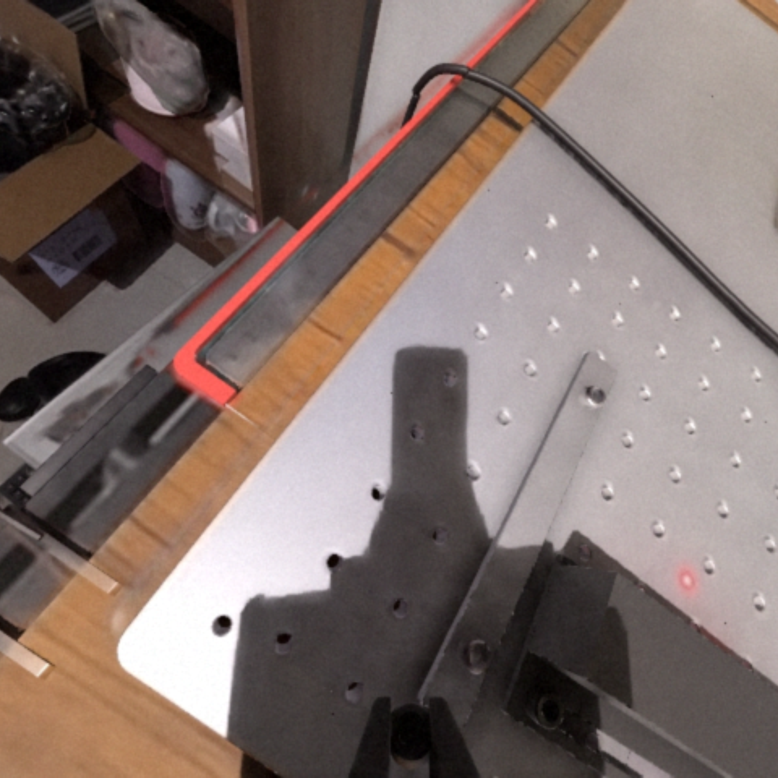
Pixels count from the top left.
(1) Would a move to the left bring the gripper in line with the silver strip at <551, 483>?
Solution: no
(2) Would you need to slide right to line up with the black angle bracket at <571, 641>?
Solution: yes
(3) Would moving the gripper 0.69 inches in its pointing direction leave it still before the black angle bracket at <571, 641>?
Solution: yes
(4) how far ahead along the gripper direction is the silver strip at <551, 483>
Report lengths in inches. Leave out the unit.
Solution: 3
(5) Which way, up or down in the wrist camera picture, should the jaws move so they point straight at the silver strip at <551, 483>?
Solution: up
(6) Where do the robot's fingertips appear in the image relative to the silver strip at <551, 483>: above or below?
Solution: below
